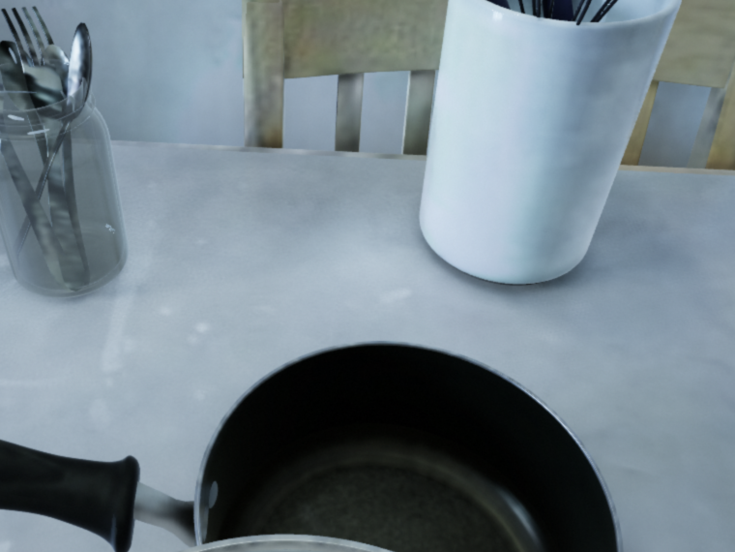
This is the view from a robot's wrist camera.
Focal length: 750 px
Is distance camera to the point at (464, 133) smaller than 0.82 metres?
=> Yes.
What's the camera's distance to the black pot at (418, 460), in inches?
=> About 15.8 inches.
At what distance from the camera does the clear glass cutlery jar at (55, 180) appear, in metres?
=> About 0.407 metres.
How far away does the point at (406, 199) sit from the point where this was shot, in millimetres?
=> About 579 millimetres.
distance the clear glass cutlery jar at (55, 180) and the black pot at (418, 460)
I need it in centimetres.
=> About 25.2 centimetres.
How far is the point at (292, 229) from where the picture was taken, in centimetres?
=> About 54.2 centimetres.
